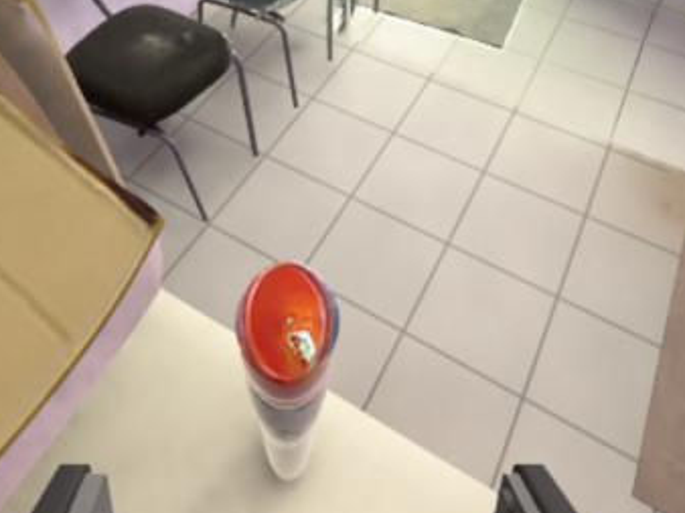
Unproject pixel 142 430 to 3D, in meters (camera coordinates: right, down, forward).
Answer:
(-0.132, 0.112, 0.314)

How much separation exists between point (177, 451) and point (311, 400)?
0.585 feet

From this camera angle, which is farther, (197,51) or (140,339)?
(197,51)

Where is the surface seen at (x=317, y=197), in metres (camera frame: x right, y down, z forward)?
(-0.100, -0.204, 1.643)

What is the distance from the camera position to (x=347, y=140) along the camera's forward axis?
1.777 metres

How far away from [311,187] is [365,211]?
20.2cm

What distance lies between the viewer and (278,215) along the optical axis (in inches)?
62.67

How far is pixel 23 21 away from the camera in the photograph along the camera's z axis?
0.210 meters

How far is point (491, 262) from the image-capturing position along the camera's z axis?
160.1 cm

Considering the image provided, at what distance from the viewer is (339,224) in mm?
1604

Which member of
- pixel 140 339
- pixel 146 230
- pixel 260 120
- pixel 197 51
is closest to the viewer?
pixel 146 230

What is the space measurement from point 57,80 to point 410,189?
1.515m

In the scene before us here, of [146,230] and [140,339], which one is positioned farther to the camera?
[140,339]

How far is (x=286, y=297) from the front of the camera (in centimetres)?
16.8

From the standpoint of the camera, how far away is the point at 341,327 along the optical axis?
4.721 feet

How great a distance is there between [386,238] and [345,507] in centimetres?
131.1

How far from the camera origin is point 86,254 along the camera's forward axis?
16.5 centimetres
